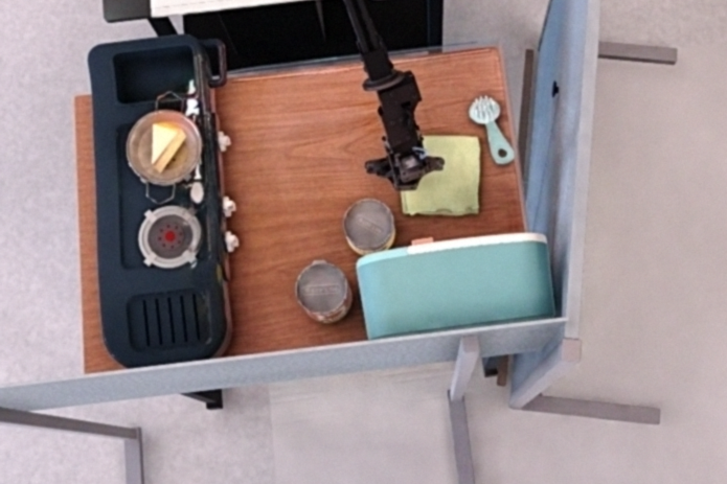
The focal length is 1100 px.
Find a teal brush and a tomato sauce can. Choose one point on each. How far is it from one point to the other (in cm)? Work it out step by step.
Teal brush: pixel (480, 109), depth ≈ 147.8 cm
Tomato sauce can: pixel (331, 305), depth ≈ 136.5 cm
Gap in the image plane ≈ 31.8 cm
Depth gap = 147.8 - 136.5 = 11.3 cm
Straight-line distance = √(gap in the image plane² + depth gap²) = √(31.8² + 11.3²) = 33.7 cm
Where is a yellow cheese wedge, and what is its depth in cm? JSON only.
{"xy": [171, 135], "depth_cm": 140.9}
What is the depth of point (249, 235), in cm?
146.7
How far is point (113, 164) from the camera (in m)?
1.45
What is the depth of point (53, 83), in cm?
226.1
